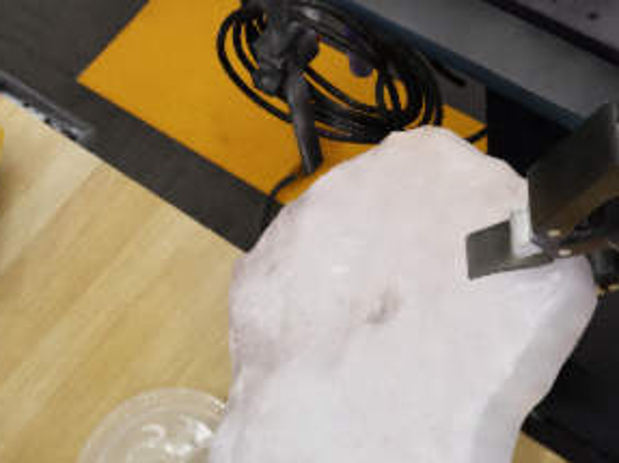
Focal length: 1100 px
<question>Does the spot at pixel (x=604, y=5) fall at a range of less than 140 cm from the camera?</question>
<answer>Yes.</answer>
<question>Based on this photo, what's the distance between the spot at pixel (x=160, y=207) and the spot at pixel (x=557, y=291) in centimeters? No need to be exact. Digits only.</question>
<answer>28</answer>
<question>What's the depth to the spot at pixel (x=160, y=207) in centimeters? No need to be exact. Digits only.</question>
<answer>64</answer>
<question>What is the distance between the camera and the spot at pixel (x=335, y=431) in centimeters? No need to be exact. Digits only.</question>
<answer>47</answer>
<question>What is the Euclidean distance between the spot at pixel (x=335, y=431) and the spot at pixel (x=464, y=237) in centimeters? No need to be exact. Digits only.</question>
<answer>10</answer>
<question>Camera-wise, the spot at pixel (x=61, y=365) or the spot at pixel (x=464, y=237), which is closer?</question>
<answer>spot at pixel (x=464, y=237)</answer>
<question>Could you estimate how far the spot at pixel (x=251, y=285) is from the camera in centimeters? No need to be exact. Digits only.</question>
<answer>54</answer>
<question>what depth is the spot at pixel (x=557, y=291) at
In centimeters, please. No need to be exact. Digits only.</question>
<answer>43</answer>
